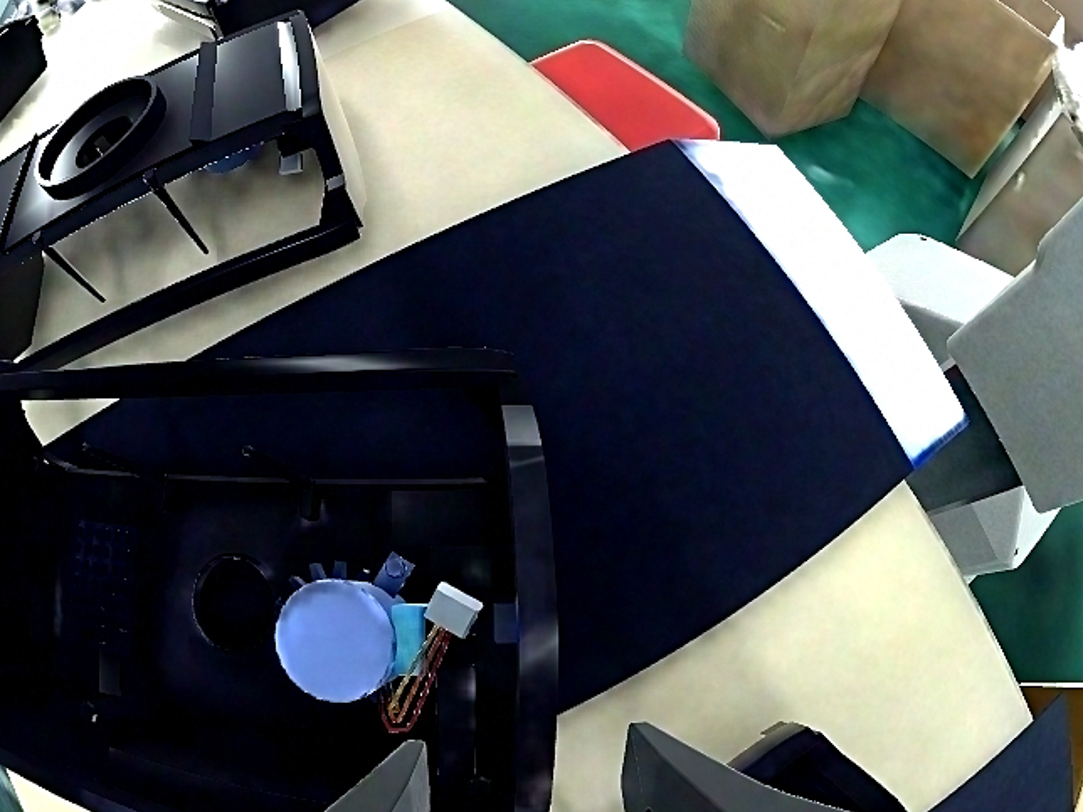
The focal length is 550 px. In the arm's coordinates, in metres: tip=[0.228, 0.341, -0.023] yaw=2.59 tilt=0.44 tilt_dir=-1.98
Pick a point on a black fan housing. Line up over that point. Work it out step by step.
Black fan housing: pixel (135, 701)
Going straight down, the gripper lands at: (526, 747)
Gap right in the image ≈ -0.112 m
Gap up in the image ≈ -0.014 m (as if seen from straight overhead; perspective puts the point's pixel above the landing spot)
Image right, in the arm's axes = (cos(yaw), sin(yaw)) = (cos(2.59), sin(2.59)) = (-0.852, 0.524)
Image up, in the arm's axes = (-sin(yaw), cos(yaw)) = (-0.524, -0.852)
Move = gap right × image right + gap up × image up = -0.112 × (-0.852, 0.524) + (-0.014) × (-0.524, -0.852) = (0.103, -0.047) m
Target = tip + move = (0.228, 0.341) + (0.103, -0.047) = (0.331, 0.294) m
Length of the move = √(0.103² + (-0.047)²) = 0.113 m
Already lined up (within 0.02 m)? 0.113 ≥ 0.02, so no
